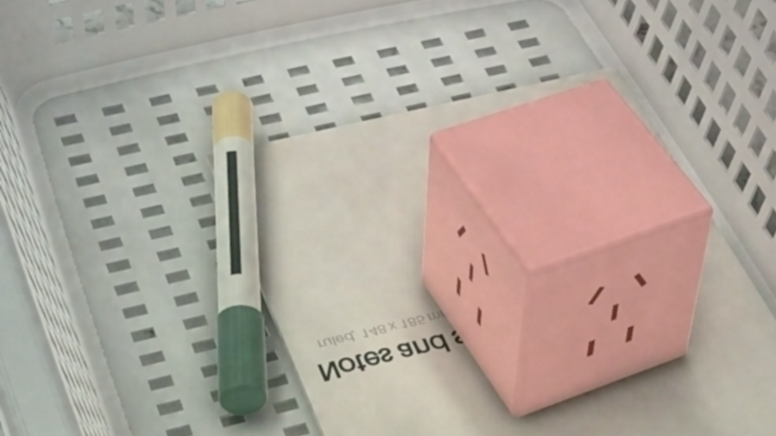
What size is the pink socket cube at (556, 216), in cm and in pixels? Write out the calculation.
Actual size: about 8.3 cm
Edge pixels: (515, 106), (618, 379)
Size in pixels = sqrt((618 - 515)^2 + (379 - 106)^2) = 292 px
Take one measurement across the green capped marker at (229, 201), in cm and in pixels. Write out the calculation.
Actual size: about 1.2 cm
Edge pixels: (214, 202), (255, 200)
Size in pixels = sqrt((255 - 214)^2 + (202 - 200)^2) = 41 px
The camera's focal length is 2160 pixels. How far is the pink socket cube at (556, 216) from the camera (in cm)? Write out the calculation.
Depth = focal length * actual size / size in pixels = 2160 * 8.3 / 292 = 61.4 cm
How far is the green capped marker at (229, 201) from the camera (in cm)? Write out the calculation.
Depth = focal length * actual size / size in pixels = 2160 * 1.2 / 41 = 63.2 cm
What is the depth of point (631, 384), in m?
0.623
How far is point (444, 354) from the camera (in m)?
0.628
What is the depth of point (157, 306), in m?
0.642
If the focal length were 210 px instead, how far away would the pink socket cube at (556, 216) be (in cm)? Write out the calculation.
Depth = focal length * actual size / size in pixels = 210 * 8.3 / 292 = 6.0 cm
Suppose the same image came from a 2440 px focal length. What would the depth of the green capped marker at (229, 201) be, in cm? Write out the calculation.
Depth = focal length * actual size / size in pixels = 2440 * 1.2 / 41 = 71.4 cm
